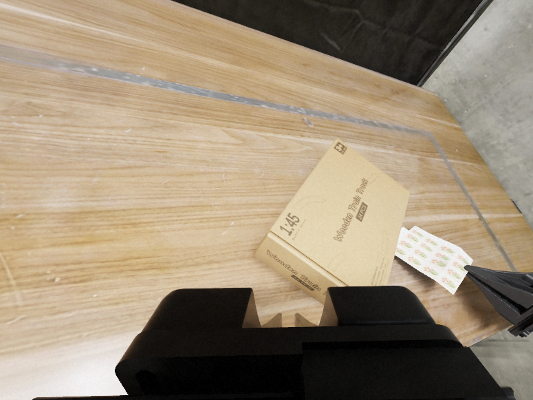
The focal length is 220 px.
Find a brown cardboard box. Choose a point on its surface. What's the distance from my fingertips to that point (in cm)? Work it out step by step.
Where the fingertips would meet: pixel (288, 319), depth: about 15.3 cm
Brown cardboard box: pixel (331, 239), depth: about 24.1 cm
Forward = object depth - fingertip depth = 24.1 - 15.3 = 8.8 cm
Right of the fingertips: about 4.8 cm
Down from the fingertips: about -4.7 cm
Distance = sqrt(forward^2 + right^2 + down^2) = sqrt(8.8^2 + 4.8^2 + (-4.7)^2) = 11.1 cm
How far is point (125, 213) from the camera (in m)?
0.24
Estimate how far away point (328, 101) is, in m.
0.51
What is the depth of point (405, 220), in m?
0.42
